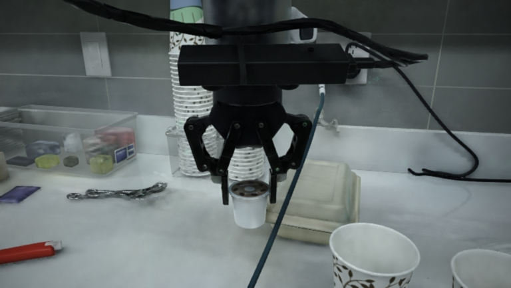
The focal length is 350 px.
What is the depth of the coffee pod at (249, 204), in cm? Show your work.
True size ~ 6.0 cm
Edge pixels: (249, 179), (249, 228)
Size in pixels = 228 - 179 = 49 px
Distance = focal length * true size / size in pixels = 350 * 6.0 / 49 = 42.9 cm
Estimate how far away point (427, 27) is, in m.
0.723
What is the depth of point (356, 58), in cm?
29.1
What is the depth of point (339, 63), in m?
0.270
